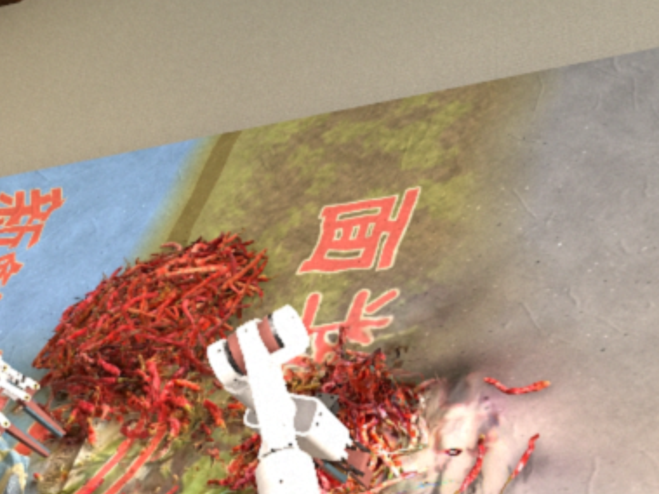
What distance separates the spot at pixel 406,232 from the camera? Approximately 2.10 meters.
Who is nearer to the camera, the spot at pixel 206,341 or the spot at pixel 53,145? The spot at pixel 206,341, I think.
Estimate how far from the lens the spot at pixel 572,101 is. That's 2.17 meters.
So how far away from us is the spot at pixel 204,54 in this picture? Roughly 2.92 meters.
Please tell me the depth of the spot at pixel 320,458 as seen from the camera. That's 1.47 meters.
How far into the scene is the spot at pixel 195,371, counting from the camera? I'd estimate 2.06 meters.
